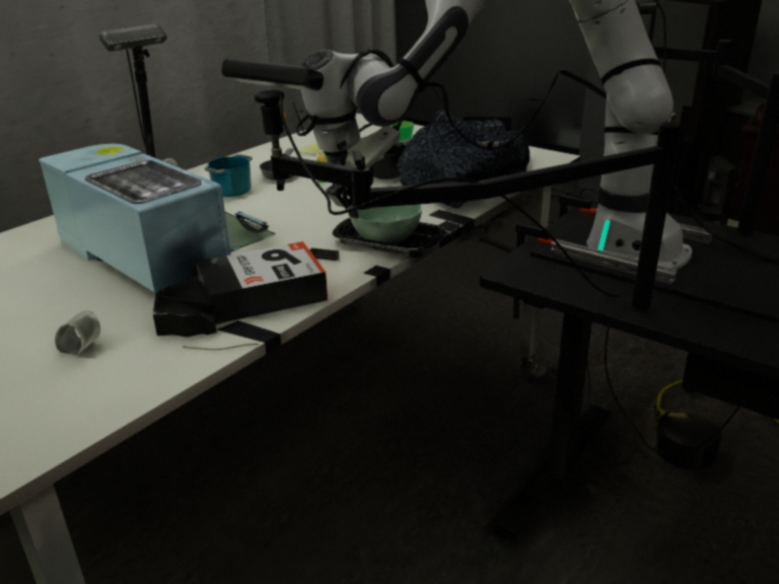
**Straight-line distance, the teal pot seen at <236, 164> to the grey hollow cylinder seen at <91, 326>?**
0.85 metres

**I need the length of the grey hollow cylinder seen at <91, 326>.**
0.09 metres

**With the gripper opened to 0.023 metres, will the grey hollow cylinder seen at <91, 326> fit between the fingers? True or false?**
false

**From the camera, how far is the teal pot?**
2.02 metres

